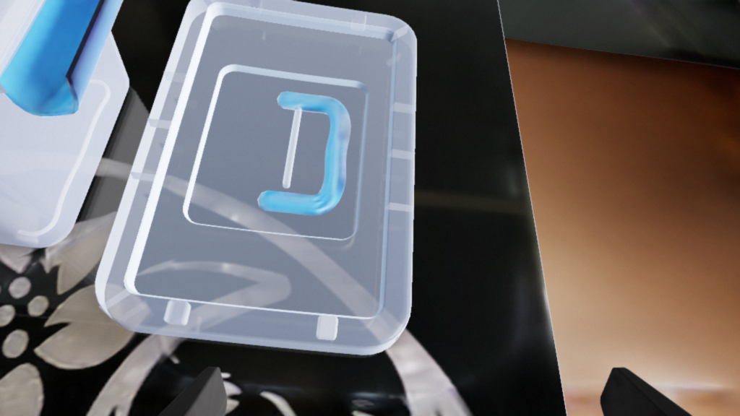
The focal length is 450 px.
what sideways move puts the gripper in line with the clear plastic lid near [250, 250] in centimetres? Answer in JSON. Use signs: + is right.
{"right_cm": -9.0}
How far must I translate sideways so my jaws align with the spot at [466, 231] in centimetres? Answer in JSON. Count right as positive.
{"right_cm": 6.0}
How far should the end effector advance along its axis to be level with the clear plastic lid near [250, 250] in centimetres? Answer in JSON.
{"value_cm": 16.1}
